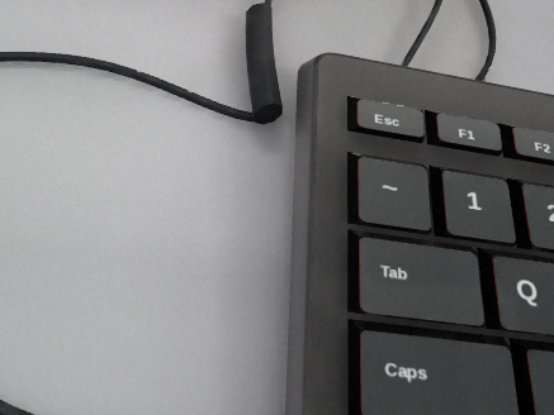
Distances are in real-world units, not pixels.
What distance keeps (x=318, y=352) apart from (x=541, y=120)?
84mm

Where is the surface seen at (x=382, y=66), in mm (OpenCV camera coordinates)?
(25, -33, 165)

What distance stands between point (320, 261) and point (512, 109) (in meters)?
0.07

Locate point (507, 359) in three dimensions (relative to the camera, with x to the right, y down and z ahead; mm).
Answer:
(42, 28, 131)

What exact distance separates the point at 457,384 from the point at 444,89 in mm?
72

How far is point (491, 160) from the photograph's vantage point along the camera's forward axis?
0.16m

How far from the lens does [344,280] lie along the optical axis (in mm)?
135

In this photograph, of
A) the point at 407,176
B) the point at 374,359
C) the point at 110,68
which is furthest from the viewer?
the point at 110,68

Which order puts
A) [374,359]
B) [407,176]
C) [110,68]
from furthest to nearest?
[110,68], [407,176], [374,359]

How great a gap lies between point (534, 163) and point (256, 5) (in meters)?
0.08

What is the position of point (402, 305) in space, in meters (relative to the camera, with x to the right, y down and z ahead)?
(0.023, 0.018, 0.131)

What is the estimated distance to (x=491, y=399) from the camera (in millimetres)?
126

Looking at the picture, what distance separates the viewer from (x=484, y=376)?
12.8cm

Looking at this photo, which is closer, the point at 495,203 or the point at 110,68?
the point at 495,203

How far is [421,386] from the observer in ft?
0.41

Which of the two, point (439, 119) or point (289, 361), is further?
point (439, 119)

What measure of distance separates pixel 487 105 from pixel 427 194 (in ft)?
0.12

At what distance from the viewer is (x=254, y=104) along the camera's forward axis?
0.557 ft

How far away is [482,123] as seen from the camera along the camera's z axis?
159 mm

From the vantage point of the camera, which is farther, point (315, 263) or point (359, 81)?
point (359, 81)

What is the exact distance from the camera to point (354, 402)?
0.12 metres

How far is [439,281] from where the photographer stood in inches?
5.34
